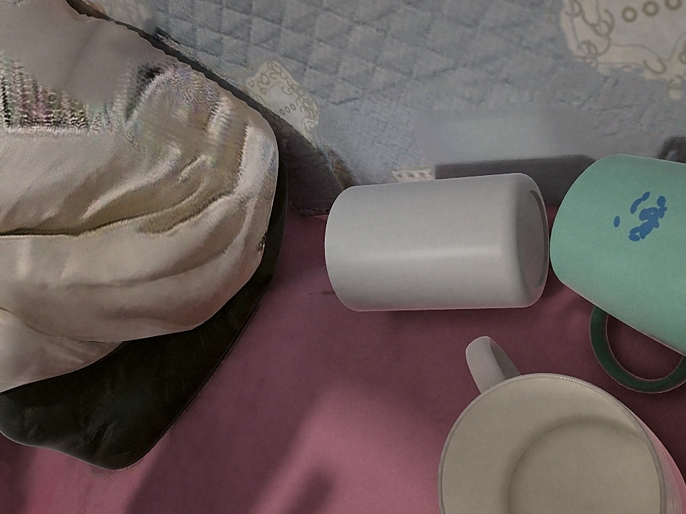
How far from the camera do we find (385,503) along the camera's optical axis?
0.36 meters

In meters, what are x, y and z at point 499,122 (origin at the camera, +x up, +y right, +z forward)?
(0.087, 0.101, 0.397)

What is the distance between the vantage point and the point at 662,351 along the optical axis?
0.987 feet

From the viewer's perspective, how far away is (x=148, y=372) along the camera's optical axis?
18.79 inches

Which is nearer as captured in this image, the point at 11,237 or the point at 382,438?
the point at 382,438

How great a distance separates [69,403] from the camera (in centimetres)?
46.9

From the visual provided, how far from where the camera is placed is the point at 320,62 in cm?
45.1

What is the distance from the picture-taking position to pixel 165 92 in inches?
18.99

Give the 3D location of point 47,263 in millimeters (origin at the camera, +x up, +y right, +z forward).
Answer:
(-5, -198, 415)

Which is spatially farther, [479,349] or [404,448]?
[404,448]

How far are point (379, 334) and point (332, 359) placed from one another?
0.128ft

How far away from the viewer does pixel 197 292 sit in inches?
17.25

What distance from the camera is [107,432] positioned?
49.4 cm

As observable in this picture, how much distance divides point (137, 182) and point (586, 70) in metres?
0.29

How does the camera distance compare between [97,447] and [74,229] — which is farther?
[97,447]

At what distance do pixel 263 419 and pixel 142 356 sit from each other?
0.11 m

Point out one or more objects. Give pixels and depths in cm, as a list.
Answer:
- plain white cup [506, 263]: 31.0 cm
- teal green cup [654, 207]: 25.6 cm

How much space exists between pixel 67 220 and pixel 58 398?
149 millimetres
